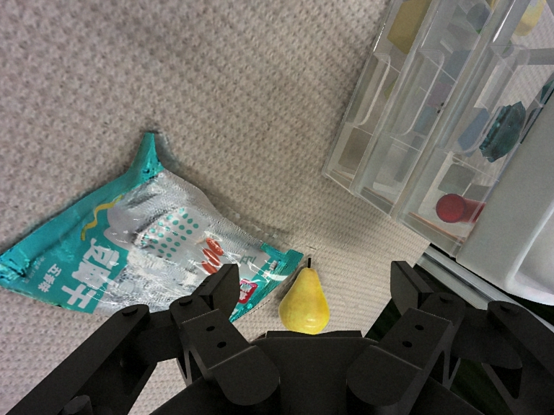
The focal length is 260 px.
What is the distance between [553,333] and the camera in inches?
2.71

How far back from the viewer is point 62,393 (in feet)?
0.23

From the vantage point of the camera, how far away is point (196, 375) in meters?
0.09

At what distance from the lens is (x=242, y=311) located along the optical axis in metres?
0.33

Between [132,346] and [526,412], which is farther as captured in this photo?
[132,346]

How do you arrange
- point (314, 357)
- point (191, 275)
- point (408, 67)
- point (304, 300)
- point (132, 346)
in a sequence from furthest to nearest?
point (304, 300), point (191, 275), point (408, 67), point (132, 346), point (314, 357)

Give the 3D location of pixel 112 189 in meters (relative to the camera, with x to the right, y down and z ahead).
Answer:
(-0.135, -0.015, 0.233)

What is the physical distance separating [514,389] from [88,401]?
0.393 ft

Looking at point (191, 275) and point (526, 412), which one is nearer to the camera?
point (526, 412)

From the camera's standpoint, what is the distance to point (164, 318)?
10.6 cm

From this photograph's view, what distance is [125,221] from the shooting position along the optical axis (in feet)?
0.71

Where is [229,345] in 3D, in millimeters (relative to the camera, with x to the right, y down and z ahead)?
(-12, 38, 72)

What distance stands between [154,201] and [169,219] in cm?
1.9

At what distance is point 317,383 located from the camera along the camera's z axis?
2.50 inches

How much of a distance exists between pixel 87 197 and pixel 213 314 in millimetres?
206

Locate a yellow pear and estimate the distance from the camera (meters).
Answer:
[312,318], 0.333 meters

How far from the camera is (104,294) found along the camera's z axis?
9.93 inches

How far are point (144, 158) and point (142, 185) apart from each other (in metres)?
0.02
